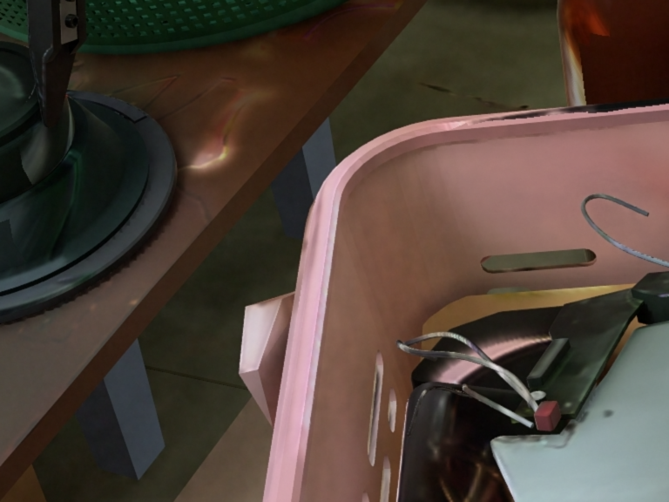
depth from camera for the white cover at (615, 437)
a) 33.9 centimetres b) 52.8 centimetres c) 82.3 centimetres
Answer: b)
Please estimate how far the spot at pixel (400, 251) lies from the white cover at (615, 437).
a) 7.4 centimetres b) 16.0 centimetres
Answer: b)
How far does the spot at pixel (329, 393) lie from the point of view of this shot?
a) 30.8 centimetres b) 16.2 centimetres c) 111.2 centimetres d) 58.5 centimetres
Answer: d)
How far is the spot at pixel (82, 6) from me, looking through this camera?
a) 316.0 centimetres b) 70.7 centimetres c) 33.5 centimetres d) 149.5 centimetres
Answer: b)
